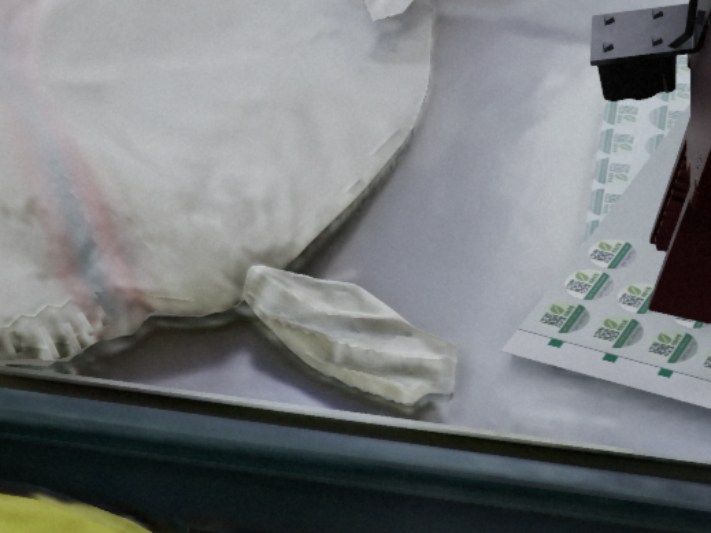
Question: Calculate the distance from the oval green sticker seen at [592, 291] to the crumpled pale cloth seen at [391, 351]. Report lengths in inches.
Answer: About 4.1in.

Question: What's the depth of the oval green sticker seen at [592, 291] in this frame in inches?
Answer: About 43.1in.

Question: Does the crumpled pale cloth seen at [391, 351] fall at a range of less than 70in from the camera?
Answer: Yes.

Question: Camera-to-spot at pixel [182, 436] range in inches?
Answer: About 33.1in.

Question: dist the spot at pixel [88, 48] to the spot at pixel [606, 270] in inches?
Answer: About 10.6in.

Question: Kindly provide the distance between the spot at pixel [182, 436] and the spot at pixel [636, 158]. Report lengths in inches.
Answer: About 15.8in.

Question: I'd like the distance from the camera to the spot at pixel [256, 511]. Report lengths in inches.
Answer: About 33.9in.

